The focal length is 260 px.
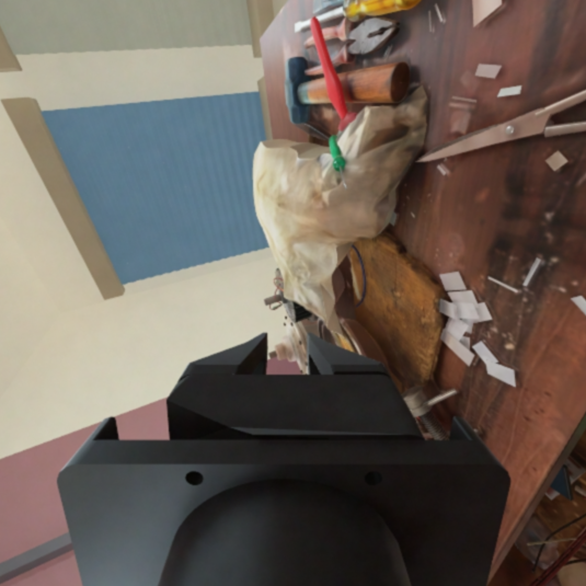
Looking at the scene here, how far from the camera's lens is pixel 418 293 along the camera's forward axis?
12.73 inches

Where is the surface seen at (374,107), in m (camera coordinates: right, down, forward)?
(0.088, -0.204, 0.253)

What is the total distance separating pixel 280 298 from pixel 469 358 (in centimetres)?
31.7

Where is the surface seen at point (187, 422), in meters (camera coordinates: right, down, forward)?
(-0.030, 0.035, 0.082)

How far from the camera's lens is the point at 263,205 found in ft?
1.356

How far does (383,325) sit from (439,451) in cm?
37.5

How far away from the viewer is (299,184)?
355 millimetres

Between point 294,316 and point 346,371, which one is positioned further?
point 294,316

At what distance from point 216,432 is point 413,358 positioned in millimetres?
358

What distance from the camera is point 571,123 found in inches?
5.77

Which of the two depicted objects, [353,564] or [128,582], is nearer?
[353,564]

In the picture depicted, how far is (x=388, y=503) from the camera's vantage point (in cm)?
7.0

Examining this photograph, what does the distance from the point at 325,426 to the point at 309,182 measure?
1.084ft

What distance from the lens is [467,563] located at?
0.254ft

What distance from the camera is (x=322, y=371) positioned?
112 millimetres

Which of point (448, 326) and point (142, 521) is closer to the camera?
point (142, 521)

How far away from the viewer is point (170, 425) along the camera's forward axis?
0.085 metres
